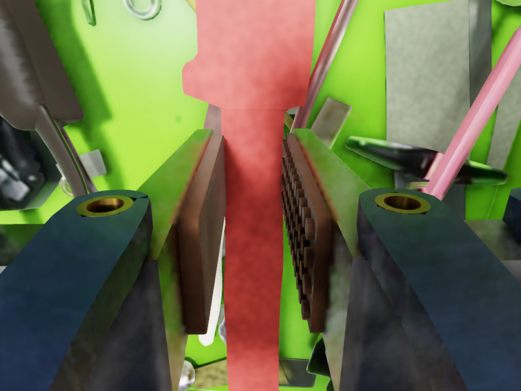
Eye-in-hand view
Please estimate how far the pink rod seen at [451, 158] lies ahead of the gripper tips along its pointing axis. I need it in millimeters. Around 18 millimeters
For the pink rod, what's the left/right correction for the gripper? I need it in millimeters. Right 63 millimeters
